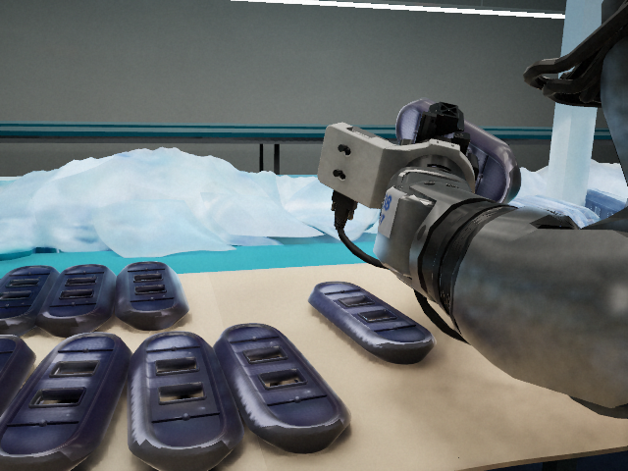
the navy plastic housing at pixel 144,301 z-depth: 50 cm
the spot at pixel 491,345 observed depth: 24 cm
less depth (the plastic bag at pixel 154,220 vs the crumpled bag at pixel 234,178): the plastic bag
